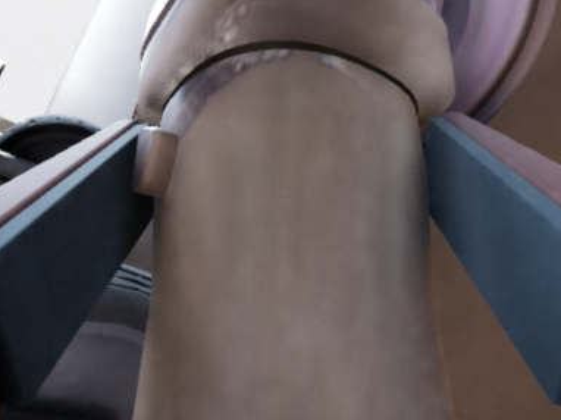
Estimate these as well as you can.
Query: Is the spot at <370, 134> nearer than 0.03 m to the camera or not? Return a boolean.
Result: False
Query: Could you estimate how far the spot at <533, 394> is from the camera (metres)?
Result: Approximately 0.156 m.
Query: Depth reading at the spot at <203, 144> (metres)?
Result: Approximately 0.080 m.
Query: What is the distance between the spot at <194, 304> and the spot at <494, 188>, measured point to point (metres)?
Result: Approximately 0.047 m.
